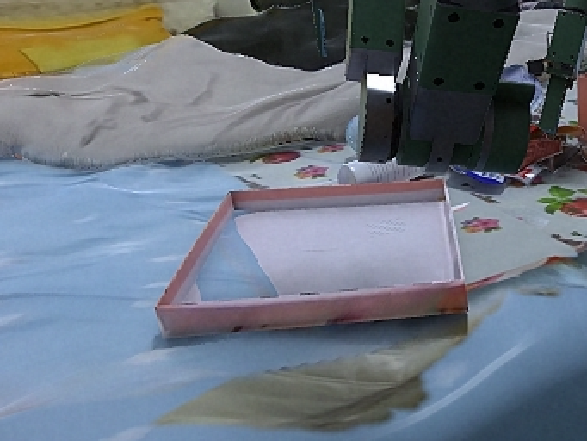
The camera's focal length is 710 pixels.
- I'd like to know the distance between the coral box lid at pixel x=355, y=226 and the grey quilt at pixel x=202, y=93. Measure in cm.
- 63.3 centimetres
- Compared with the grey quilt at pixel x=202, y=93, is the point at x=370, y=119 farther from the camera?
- no
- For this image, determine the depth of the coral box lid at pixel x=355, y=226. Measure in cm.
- 92.7 centimetres
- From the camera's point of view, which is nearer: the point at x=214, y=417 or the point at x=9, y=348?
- the point at x=214, y=417
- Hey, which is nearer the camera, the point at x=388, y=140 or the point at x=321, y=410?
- the point at x=388, y=140
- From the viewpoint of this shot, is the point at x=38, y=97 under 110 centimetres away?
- no
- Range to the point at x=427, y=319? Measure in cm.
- 68.8 centimetres
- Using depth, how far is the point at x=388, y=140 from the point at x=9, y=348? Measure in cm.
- 49.8 centimetres
